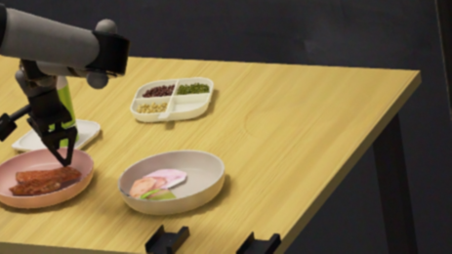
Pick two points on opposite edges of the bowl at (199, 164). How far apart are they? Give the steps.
True size ~ 19.2 cm
Edge pixels: (119, 191), (224, 173)
Apparent size = sqrt((224 - 119)**2 + (191 - 173)**2) = 107 px
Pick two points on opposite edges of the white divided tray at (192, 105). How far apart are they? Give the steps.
True size ~ 16.0 cm
Edge pixels: (131, 103), (210, 96)
Apparent size = sqrt((210 - 131)**2 + (103 - 96)**2) = 79 px
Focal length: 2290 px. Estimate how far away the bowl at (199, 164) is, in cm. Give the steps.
Depth = focal length * true size / apparent size = 2290 * 19.2 / 107 = 410.9 cm
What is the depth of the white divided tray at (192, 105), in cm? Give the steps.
Depth = focal length * true size / apparent size = 2290 * 16.0 / 79 = 463.8 cm
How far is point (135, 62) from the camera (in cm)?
474.6
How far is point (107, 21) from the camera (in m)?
3.852
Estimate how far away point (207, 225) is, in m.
4.034
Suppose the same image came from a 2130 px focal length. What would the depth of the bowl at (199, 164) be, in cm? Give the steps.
Depth = focal length * true size / apparent size = 2130 * 19.2 / 107 = 382.2 cm
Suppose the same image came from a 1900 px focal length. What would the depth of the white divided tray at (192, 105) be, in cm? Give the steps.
Depth = focal length * true size / apparent size = 1900 * 16.0 / 79 = 384.8 cm
